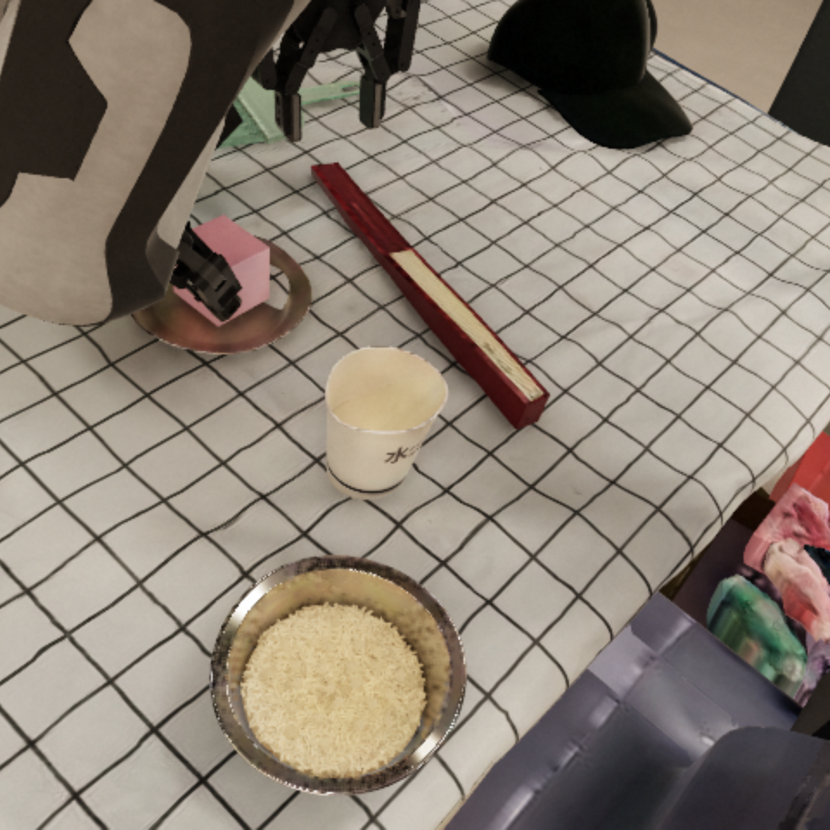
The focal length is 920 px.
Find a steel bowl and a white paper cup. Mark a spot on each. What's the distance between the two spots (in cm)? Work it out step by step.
Steel bowl: at (346, 585), depth ≈ 52.9 cm
White paper cup: at (383, 402), depth ≈ 61.5 cm
Gap across the image ≈ 10.8 cm
Depth gap = 61.5 − 52.9 = 8.6 cm
Straight-line distance = √(gap across the image² + depth gap²) = √(10.8² + 8.6²) = 13.8 cm
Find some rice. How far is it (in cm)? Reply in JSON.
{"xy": [344, 692], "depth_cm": 49.8}
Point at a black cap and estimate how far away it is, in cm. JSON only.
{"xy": [597, 64], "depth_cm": 96.7}
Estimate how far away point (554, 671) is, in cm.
55.1
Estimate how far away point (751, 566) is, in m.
1.30
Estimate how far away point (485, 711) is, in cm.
52.4
